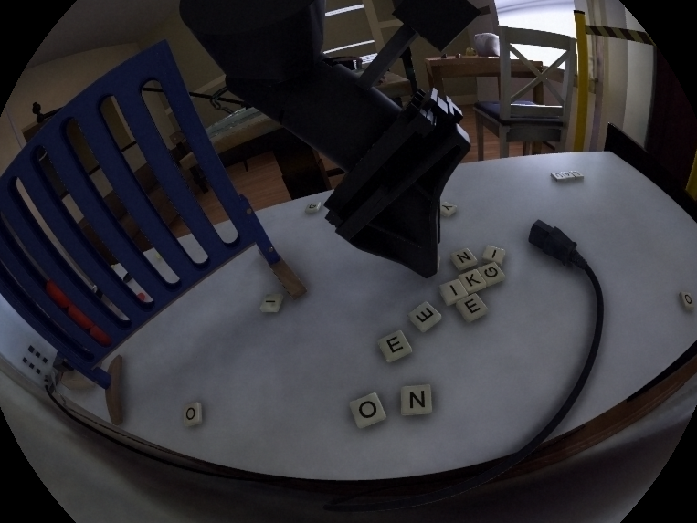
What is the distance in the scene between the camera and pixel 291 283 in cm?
23.5

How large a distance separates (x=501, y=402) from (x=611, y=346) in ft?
0.336

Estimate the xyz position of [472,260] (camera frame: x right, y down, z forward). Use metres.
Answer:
(0.106, -0.001, 0.205)

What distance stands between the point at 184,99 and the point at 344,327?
0.216 metres

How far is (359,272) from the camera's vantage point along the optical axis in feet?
0.784

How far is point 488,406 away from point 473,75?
152.7cm

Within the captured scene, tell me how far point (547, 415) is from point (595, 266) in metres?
0.147

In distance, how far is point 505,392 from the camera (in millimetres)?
128

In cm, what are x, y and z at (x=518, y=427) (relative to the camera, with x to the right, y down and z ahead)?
(10.1, 9.9, 10.9)

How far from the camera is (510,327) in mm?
158

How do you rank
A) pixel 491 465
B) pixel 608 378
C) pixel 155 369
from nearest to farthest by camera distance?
pixel 608 378 → pixel 155 369 → pixel 491 465

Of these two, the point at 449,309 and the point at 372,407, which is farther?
the point at 449,309

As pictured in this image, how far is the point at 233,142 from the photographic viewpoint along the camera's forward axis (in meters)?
0.532

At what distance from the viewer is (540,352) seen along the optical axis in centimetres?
13.6

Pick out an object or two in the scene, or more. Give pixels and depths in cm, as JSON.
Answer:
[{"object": "black power cable", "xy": [564, 254], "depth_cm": 17.1}, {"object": "blue slatted rack", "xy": [118, 82], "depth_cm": 9.9}]

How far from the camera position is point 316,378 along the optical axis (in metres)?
0.173

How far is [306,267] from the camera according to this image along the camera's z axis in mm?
264
